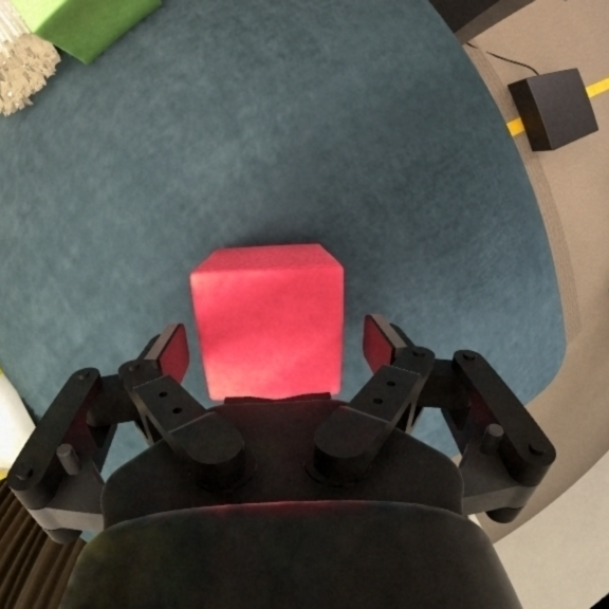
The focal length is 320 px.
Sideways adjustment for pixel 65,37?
left by 12.7 cm

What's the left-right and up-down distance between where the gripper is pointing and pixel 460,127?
right by 13.5 cm, up by 12.5 cm

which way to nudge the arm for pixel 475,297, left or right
right

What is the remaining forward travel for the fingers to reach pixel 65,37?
around 2.5 cm

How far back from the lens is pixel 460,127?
around 18.0 cm

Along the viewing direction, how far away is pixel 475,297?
around 22.3 cm

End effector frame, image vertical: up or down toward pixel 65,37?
up

